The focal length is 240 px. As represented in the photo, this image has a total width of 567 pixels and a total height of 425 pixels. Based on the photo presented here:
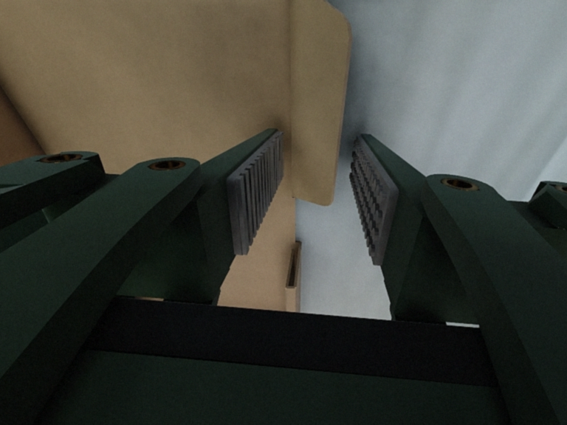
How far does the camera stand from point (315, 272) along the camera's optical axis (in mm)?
190

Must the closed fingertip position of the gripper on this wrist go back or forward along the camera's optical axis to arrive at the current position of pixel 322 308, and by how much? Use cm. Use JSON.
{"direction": "forward", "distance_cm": 10.3}

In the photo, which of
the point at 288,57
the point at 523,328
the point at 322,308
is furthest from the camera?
the point at 322,308

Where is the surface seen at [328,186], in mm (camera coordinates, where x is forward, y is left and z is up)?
(111, -22, 12)

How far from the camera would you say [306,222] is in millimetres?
161

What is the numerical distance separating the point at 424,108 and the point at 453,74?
0.054 ft

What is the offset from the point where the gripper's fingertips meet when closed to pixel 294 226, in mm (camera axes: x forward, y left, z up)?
(44, 8, -35)

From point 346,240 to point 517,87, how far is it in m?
0.118

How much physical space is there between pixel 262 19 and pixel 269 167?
60 mm

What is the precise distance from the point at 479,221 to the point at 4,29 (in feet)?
0.596

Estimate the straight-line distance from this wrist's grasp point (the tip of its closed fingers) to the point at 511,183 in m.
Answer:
0.111

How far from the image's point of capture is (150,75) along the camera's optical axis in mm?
117

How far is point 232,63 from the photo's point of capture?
109mm

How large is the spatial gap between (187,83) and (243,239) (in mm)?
90

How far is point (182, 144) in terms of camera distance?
0.447ft

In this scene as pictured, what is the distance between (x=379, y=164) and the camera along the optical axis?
69 millimetres

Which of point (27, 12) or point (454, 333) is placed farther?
point (27, 12)

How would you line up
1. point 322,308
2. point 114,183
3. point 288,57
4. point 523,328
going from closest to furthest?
1. point 523,328
2. point 114,183
3. point 288,57
4. point 322,308

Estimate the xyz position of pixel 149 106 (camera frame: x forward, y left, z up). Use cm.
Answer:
(12.6, 6.3, 5.1)

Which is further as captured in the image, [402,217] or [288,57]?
[288,57]

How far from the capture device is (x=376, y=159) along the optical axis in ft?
0.242

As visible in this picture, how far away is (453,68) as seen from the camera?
0.320 ft

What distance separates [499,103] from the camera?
10.2 centimetres

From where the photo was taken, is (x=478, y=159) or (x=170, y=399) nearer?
(x=170, y=399)

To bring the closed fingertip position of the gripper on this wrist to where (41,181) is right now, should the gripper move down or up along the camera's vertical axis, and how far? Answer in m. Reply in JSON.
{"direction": "down", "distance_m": 0.022}

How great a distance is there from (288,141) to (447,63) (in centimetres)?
7.8

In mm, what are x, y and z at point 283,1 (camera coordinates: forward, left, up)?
(93, -1, 80)
